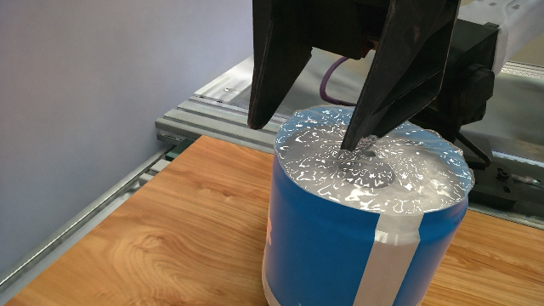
camera distance difference the surface at (206, 84) vs the surface at (328, 229) (inches): 14.8
farther object (the surface at (206, 99) | the surface at (279, 243)): surface at (206, 99)
shallower of the surface at (458, 285) and the surface at (116, 136): surface at (458, 285)
the surface at (104, 272) camera range (inches): 9.8
point-to-point distance the surface at (206, 84)–the surface at (279, 243) (inches): 15.4
